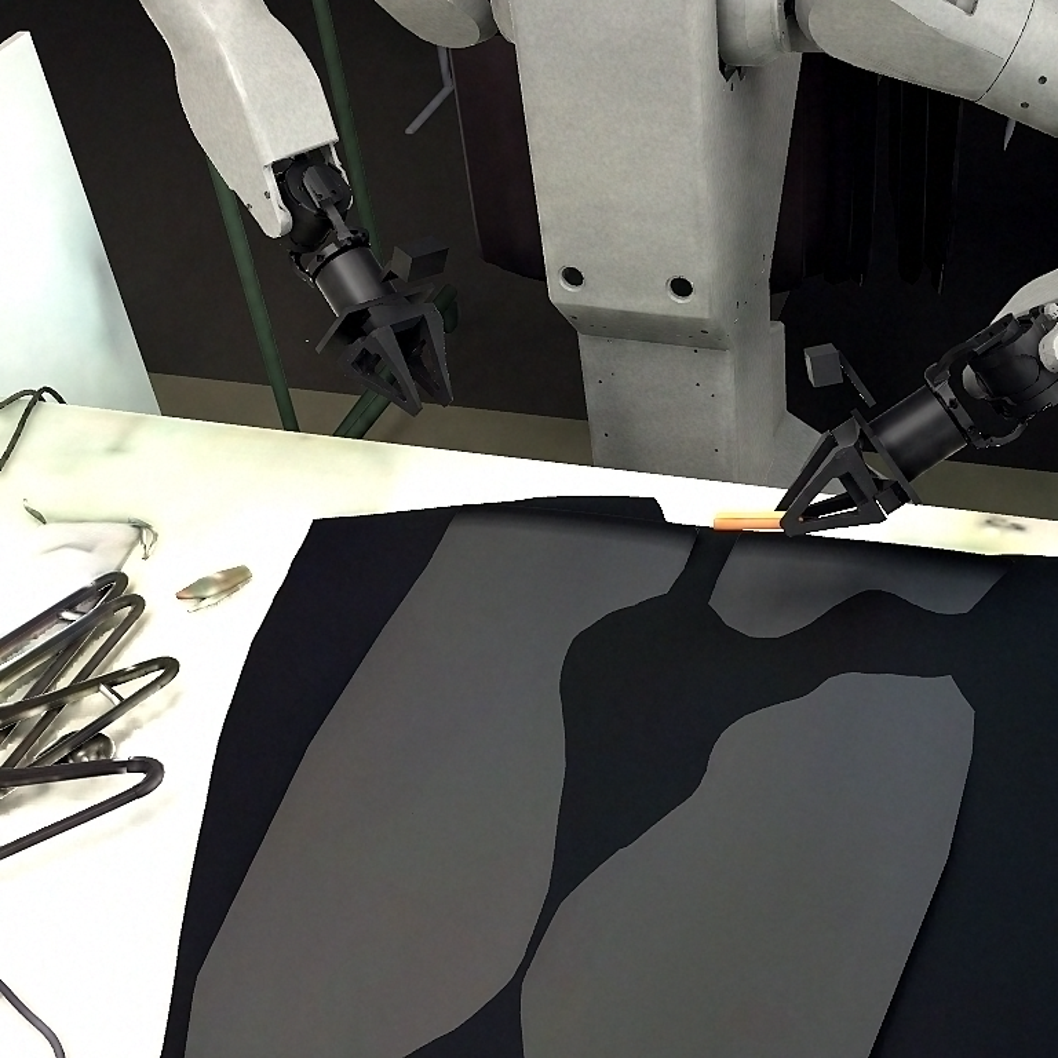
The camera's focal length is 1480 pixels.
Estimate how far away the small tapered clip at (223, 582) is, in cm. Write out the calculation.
Real size ≈ 6.3 cm
Edge pixels: (190, 599), (249, 570)
Apparent size = √((249 − 190)² + (599 − 570)²) = 66 px
Distance from the camera = focal length × real size / apparent size = 1480 × 6.3 / 66 = 141.3 cm
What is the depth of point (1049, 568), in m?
1.264
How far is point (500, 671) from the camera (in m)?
1.260
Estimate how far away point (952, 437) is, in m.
1.147
